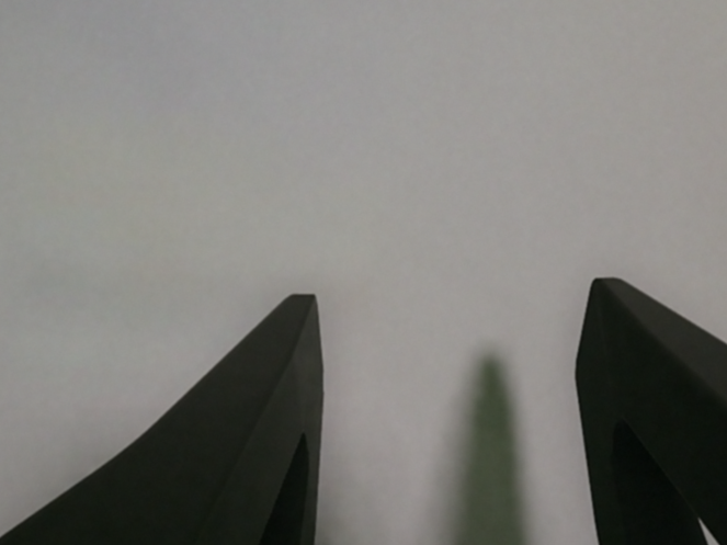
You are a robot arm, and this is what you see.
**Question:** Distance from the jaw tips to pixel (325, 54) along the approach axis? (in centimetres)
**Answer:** Approximately 6 centimetres

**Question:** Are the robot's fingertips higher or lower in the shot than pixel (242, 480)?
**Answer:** Higher

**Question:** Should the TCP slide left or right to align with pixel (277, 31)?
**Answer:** Left

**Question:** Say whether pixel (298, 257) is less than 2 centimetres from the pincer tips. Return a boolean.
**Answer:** False

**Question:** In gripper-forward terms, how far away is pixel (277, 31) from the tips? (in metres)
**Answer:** Approximately 0.06 metres

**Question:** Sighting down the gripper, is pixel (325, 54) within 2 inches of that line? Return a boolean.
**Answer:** True

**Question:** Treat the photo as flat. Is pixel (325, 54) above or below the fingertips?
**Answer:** Above

